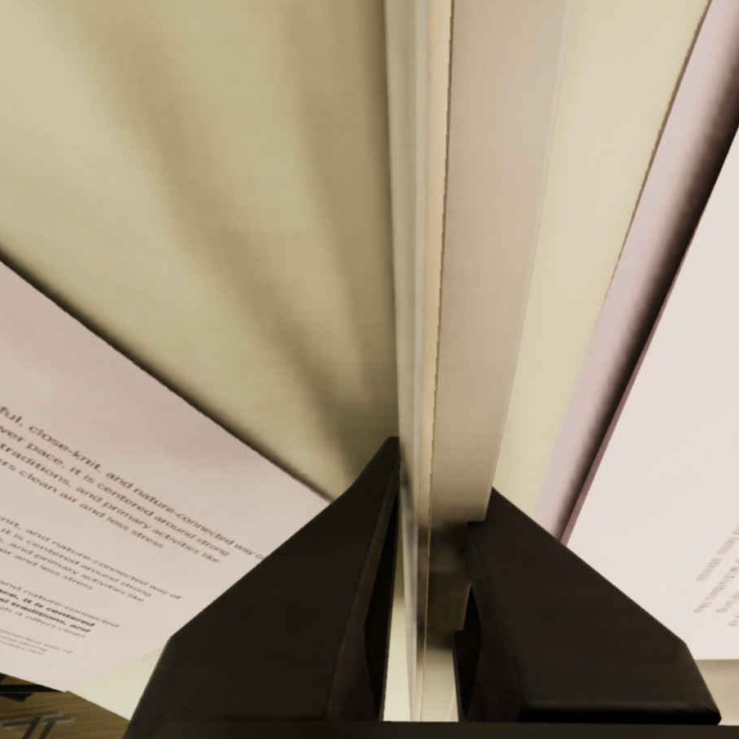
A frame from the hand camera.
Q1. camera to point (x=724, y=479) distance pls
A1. about 97 mm

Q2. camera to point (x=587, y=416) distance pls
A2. about 102 mm

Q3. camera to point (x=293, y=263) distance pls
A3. about 121 mm

